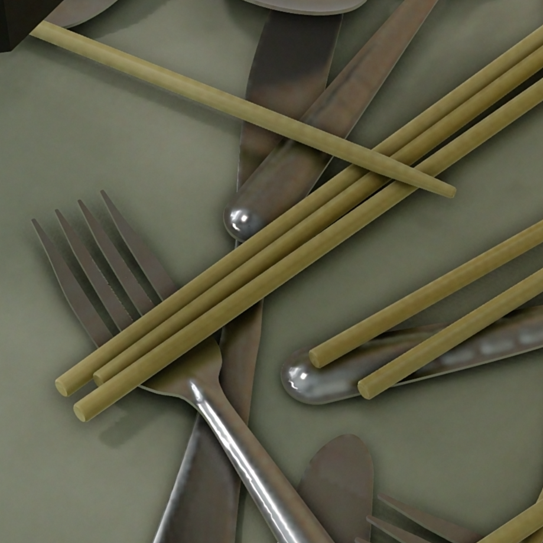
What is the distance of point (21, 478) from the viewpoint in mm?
407

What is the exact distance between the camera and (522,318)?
436mm

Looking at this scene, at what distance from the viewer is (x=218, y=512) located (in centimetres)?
40.1

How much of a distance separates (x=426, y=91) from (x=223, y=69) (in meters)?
0.06

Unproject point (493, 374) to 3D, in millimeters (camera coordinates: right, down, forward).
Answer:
(53, 25, 433)

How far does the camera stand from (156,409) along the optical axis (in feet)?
1.38

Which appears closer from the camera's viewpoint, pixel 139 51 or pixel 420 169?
pixel 420 169

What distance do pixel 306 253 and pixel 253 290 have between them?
1.7 cm

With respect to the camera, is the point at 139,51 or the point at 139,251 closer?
the point at 139,251

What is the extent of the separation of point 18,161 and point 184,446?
0.307 feet

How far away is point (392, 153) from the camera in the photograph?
1.521ft

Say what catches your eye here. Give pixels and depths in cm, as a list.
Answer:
- yellow chopstick (130, 64): 46.9 cm
- bamboo chopstick (129, 375): 41.2 cm

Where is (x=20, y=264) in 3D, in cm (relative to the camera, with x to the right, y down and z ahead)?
(-6.1, -0.2, 44.2)

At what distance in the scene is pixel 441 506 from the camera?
410 millimetres

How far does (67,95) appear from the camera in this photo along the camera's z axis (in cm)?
47.6

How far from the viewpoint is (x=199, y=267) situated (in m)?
0.45

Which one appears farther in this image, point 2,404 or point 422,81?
point 422,81
